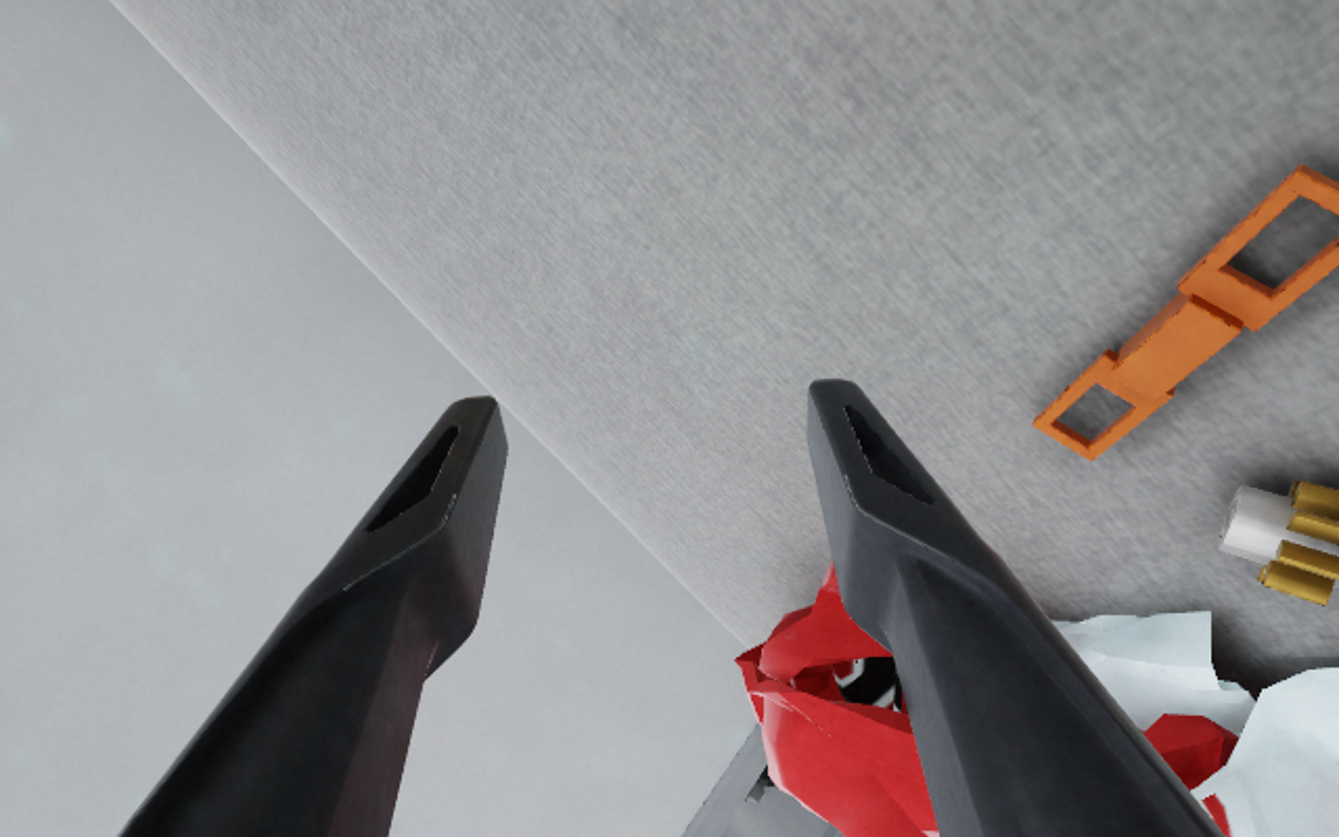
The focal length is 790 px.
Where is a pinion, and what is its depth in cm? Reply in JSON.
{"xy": [1294, 557], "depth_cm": 14.6}
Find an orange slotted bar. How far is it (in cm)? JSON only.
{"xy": [1216, 317], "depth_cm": 13.8}
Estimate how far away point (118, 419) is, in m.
0.536
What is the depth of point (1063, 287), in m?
0.160
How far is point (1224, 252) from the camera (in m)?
0.133
